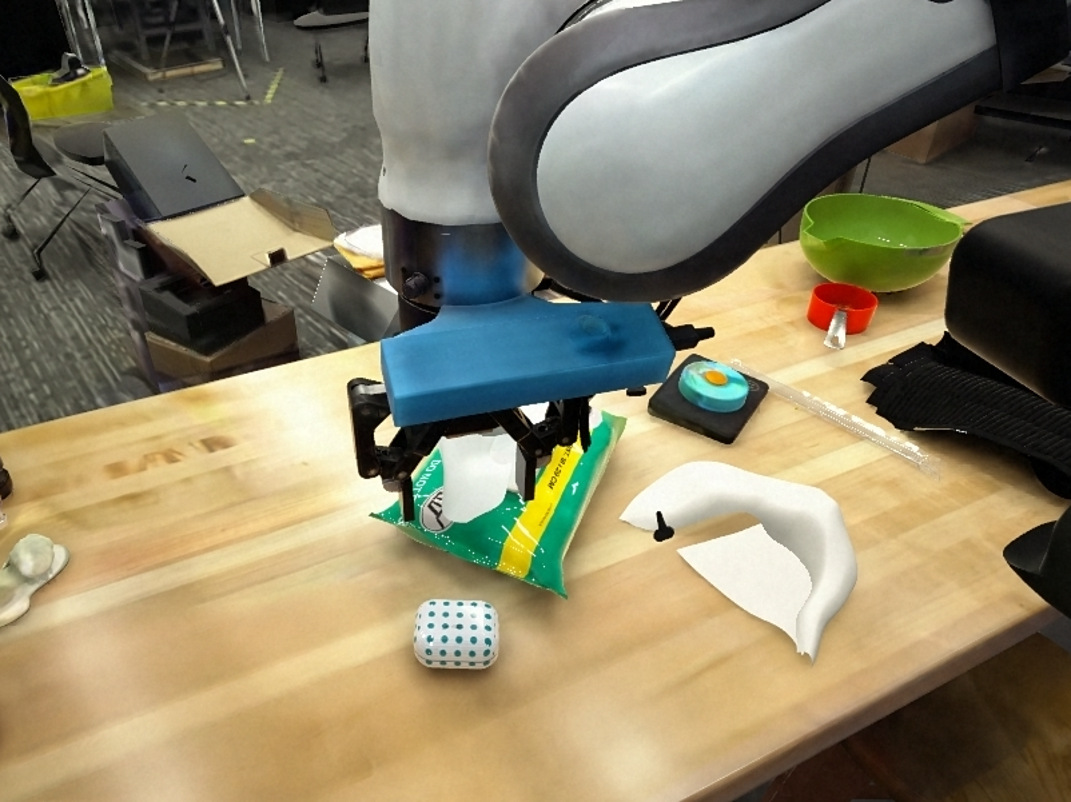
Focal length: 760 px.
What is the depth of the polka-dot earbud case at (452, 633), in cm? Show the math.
Real size: about 6.1 cm
Endpoints: (413, 633), (499, 633)
Size in the image = 499 - 413 = 86 px
Depth = focal length * real size / size in the image = 760 * 6.1 / 86 = 53.9 cm
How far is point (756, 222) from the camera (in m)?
0.238
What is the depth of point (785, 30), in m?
0.213
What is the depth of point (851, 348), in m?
0.902
